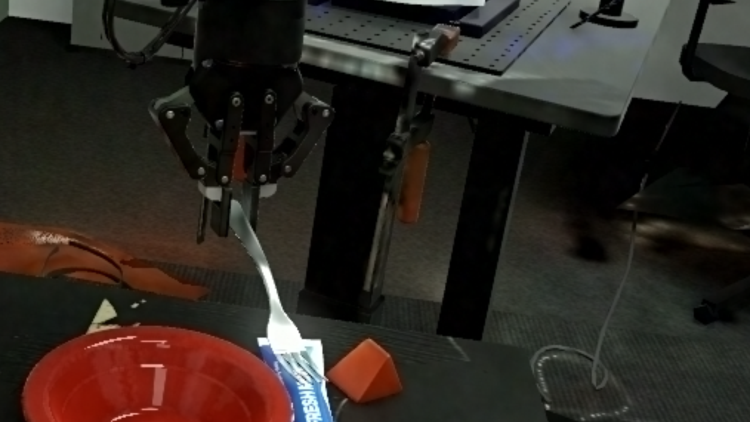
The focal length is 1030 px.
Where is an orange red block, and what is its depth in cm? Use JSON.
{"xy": [377, 376], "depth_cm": 79.0}
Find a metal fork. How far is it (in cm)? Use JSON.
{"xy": [278, 325], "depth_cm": 66.9}
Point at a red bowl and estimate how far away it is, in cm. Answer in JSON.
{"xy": [235, 418], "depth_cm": 72.3}
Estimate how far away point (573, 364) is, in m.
2.284
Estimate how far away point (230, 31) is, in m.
0.678
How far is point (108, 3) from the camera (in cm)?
73.3
